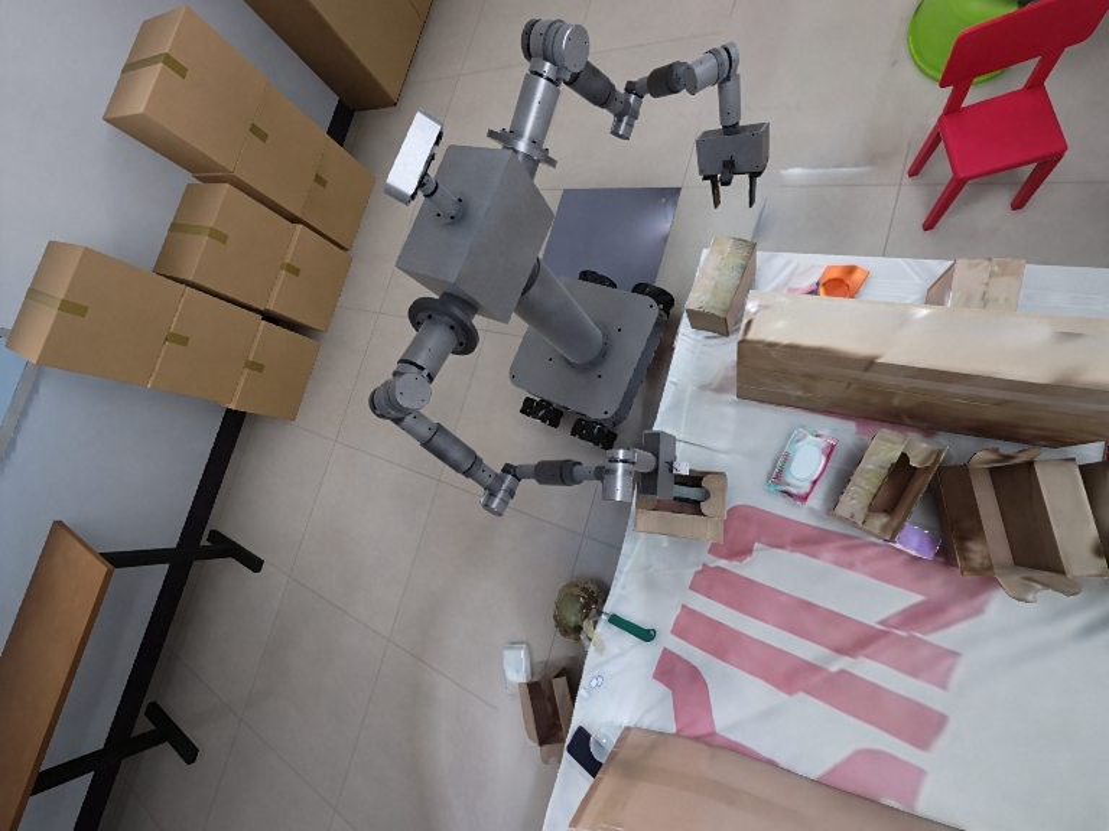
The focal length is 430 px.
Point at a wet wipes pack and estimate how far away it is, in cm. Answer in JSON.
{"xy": [805, 445], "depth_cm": 101.7}
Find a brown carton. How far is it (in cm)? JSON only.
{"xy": [706, 310], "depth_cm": 110.4}
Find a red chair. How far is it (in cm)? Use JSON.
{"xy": [1031, 130], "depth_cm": 122.2}
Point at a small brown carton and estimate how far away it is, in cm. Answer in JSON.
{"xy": [894, 479], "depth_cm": 99.5}
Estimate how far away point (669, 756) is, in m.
0.966
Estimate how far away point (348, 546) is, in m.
2.282
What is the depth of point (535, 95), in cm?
89.1
